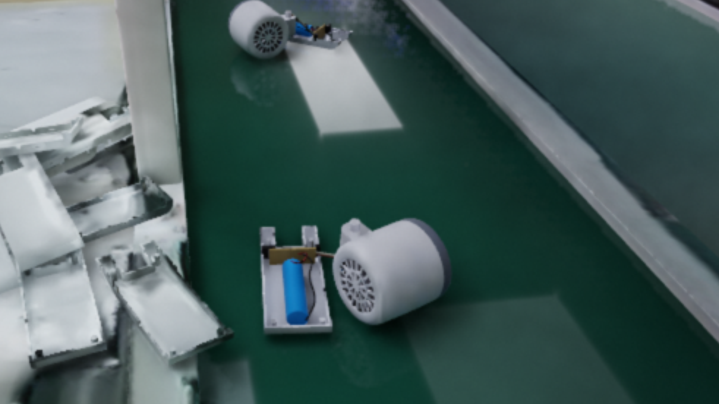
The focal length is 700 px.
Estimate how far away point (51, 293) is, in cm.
43.0
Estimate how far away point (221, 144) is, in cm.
62.8
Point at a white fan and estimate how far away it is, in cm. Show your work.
Pixel: (387, 274)
Edge pixels: (334, 271), (451, 271)
Apparent size = 451 − 334 = 117 px
Actual size ≈ 7.1 cm
Depth = focal length × actual size ÷ apparent size = 700 × 7.1 ÷ 117 = 42.5 cm
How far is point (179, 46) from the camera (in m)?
0.82
